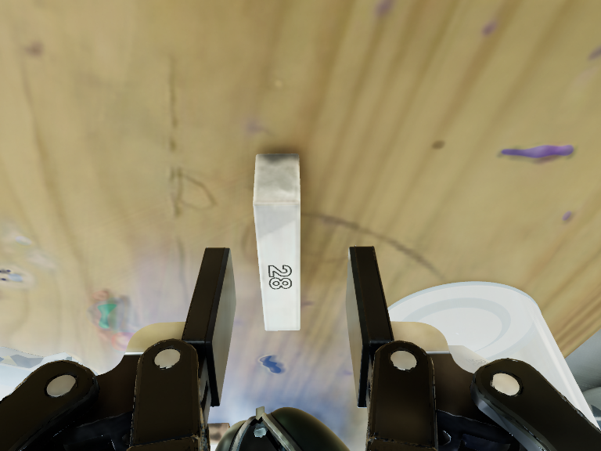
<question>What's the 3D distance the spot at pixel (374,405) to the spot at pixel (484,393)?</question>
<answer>2.1 centimetres.</answer>
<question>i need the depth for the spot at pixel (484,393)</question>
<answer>9.4 centimetres.</answer>
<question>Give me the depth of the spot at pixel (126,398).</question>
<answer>10.0 centimetres.</answer>
